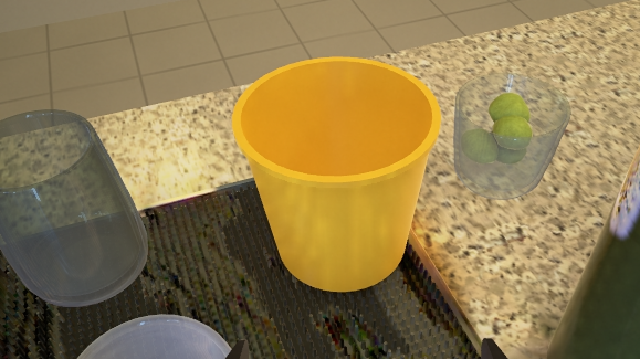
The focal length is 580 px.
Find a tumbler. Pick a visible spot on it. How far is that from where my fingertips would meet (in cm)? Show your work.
Where the fingertips would meet: pixel (364, 337), depth ≈ 13.8 cm
Tumbler: pixel (72, 228), depth ≈ 33.7 cm
Ahead = object depth − fingertip depth = 33.7 − 13.8 = 19.9 cm
Right of the fingertips ≈ -16.6 cm
Down from the fingertips ≈ -3.5 cm
Total distance = √(ahead² + right² + down²) = √(19.9² + (-16.6)² + (-3.5)²) = 26.1 cm
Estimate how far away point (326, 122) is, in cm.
40.5
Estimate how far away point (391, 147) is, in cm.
40.3
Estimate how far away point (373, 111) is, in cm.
39.4
